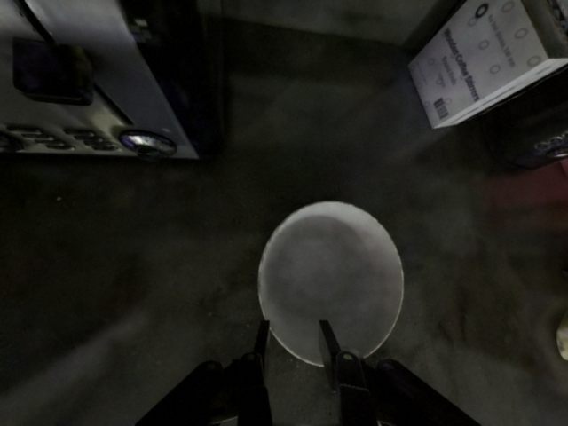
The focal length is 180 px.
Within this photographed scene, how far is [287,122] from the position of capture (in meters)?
0.287

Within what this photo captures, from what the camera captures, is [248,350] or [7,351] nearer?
[248,350]

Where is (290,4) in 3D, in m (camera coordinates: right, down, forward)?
(0.011, -0.334, 0.286)

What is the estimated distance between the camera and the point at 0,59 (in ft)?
0.335

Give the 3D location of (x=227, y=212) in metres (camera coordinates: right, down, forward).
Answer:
(-0.077, -0.001, 0.245)

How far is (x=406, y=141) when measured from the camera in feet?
1.094

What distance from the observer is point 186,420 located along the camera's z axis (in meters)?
0.078

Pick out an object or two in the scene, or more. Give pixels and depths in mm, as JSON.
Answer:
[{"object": "white printed box", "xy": [468, 50], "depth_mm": 280}, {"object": "bowl", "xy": [338, 280], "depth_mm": 260}]

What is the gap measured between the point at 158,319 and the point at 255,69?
381mm

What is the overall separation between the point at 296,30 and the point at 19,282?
520 mm

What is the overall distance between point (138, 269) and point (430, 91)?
557 mm

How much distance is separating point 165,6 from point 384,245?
10.77 inches

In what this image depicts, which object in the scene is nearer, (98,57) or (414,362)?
(98,57)

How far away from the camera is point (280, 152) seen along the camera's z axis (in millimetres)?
276

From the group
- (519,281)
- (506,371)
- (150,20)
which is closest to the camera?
(150,20)

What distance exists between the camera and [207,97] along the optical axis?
15.7cm

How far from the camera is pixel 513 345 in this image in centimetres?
31.1

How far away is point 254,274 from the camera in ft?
0.785
